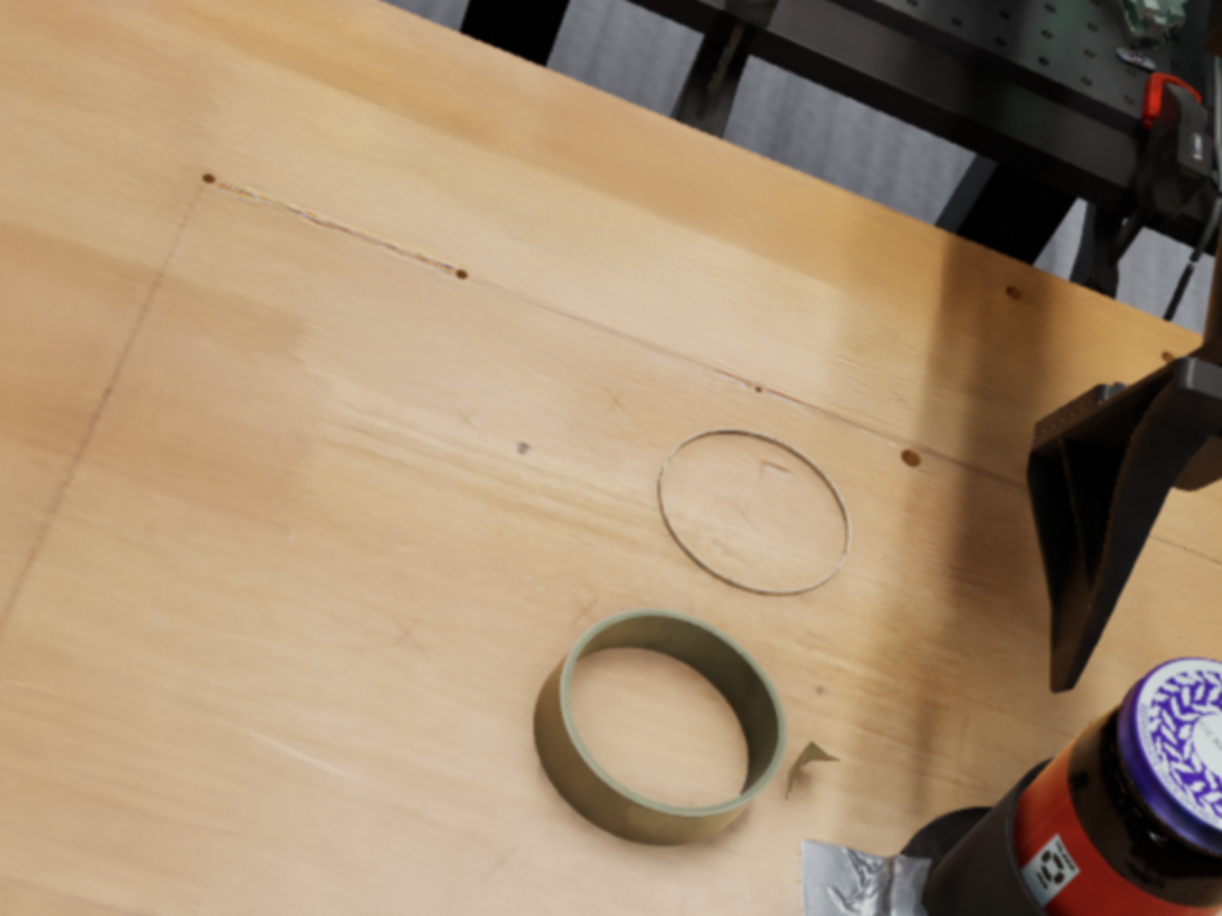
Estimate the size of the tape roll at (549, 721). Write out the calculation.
True size ~ 8.1 cm
Edge pixels: (573, 643), (741, 811)
Apparent size = sqrt((741 - 573)**2 + (811 - 643)**2) = 238 px
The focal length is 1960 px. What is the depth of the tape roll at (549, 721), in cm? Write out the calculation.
Distance from the camera = focal length * true size / apparent size = 1960 * 8.1 / 238 = 66.7 cm
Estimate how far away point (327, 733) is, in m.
0.634
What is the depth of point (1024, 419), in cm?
85.2
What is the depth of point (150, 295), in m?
0.711
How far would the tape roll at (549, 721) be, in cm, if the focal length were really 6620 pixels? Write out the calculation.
Distance from the camera = focal length * true size / apparent size = 6620 * 8.1 / 238 = 225.3 cm
